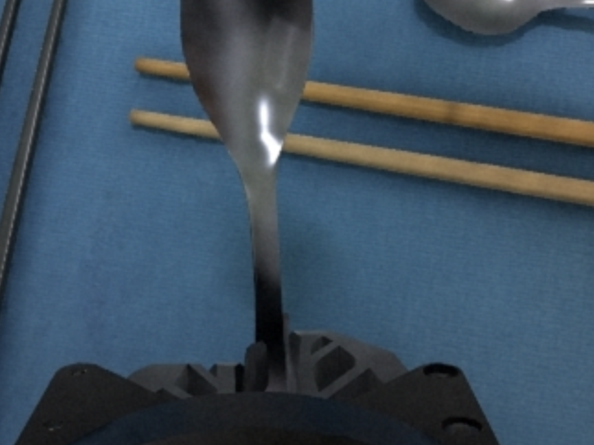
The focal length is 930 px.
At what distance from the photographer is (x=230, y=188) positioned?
0.29 meters

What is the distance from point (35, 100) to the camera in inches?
11.23

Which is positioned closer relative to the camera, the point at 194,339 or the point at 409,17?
the point at 194,339

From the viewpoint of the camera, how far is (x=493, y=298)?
11.00 inches

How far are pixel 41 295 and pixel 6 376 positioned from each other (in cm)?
2.5

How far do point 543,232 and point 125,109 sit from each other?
0.13 meters

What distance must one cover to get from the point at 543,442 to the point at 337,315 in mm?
69

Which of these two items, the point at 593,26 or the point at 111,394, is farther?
the point at 593,26

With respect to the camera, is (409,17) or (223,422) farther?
(409,17)

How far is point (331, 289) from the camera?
280 millimetres

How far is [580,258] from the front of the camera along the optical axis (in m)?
0.28

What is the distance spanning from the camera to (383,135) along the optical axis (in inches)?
11.39

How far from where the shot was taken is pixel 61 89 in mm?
292

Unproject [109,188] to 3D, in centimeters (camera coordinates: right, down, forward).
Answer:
(-5.8, -1.0, 28.6)

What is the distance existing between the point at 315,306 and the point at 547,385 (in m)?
0.07

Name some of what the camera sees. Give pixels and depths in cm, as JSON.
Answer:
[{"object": "tan wooden chopstick", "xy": [468, 116], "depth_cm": 28.3}]

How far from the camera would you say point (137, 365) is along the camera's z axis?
27.5cm

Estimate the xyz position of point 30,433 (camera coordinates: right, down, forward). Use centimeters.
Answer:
(-3.6, 2.9, 12.7)
